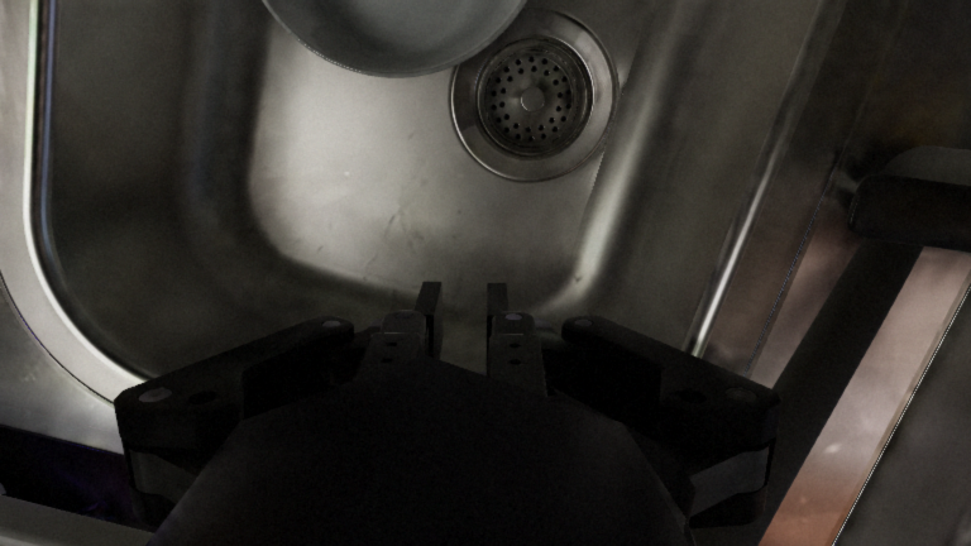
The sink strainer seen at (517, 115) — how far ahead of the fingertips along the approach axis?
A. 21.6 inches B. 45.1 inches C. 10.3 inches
C
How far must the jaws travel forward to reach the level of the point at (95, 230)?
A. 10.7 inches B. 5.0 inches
B
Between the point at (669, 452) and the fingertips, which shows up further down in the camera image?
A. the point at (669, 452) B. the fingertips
A
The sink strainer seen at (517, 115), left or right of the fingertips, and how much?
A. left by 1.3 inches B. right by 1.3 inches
B
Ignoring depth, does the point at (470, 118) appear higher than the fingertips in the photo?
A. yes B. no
A
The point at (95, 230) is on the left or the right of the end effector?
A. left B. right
A
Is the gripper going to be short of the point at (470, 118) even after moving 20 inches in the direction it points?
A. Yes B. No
B
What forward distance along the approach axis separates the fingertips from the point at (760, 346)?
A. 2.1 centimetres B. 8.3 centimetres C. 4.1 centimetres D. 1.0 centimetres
B
